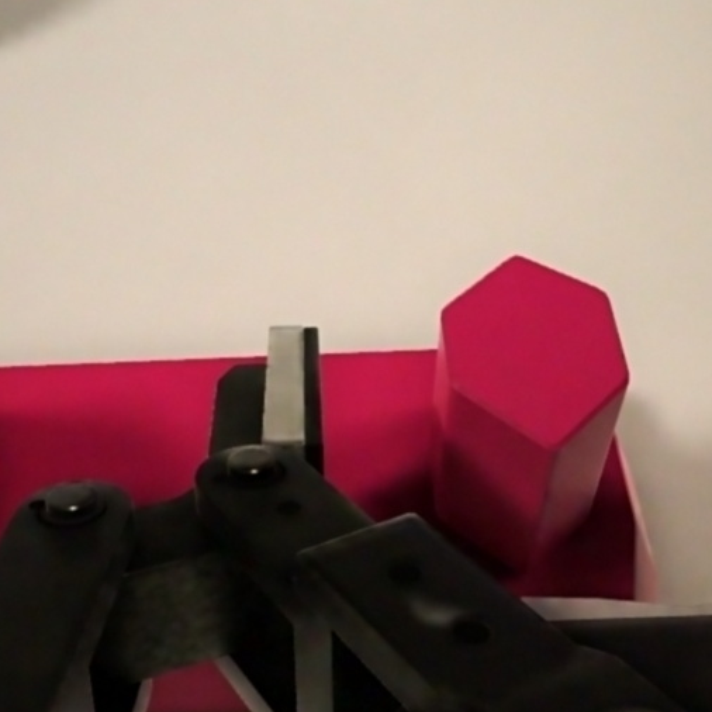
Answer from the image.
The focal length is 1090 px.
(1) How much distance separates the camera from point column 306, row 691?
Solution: 10.3 cm or so.
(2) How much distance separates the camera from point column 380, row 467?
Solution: 18.1 cm or so.
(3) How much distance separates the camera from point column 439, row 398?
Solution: 16.3 cm or so.
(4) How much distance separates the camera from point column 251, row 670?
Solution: 11.8 cm or so.
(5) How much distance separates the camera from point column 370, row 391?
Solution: 19.2 cm or so.
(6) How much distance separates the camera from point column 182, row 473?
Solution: 18.0 cm or so.
